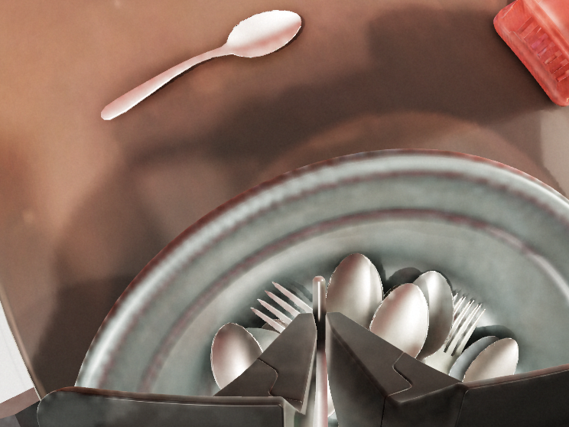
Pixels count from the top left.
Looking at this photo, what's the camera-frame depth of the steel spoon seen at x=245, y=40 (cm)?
About 27.2 cm.
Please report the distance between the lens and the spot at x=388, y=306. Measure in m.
About 0.231 m.
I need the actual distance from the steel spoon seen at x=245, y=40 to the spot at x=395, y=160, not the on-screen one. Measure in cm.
About 17.9 cm.
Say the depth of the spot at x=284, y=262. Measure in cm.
About 21.0 cm.
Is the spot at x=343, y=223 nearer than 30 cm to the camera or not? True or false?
True.
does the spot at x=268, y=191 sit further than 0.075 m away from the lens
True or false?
True.
